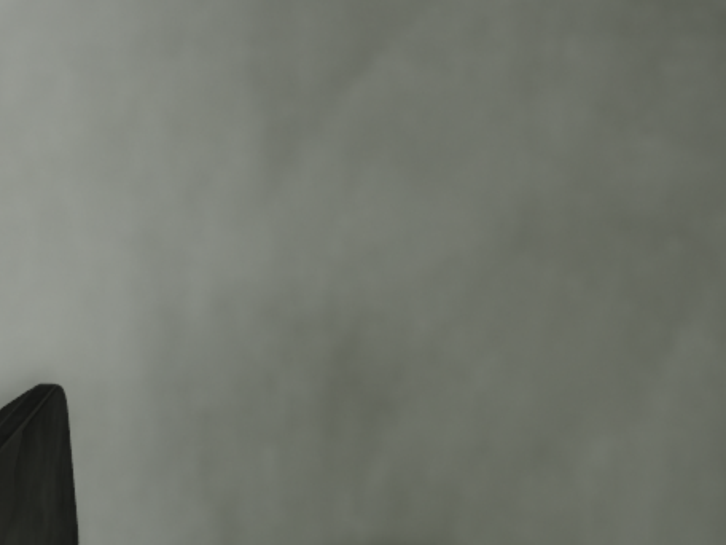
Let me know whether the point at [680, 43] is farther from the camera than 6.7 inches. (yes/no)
No
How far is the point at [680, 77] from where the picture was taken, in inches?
3.9 inches
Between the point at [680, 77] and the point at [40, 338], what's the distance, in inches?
2.6 inches
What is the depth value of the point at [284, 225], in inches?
4.7 inches
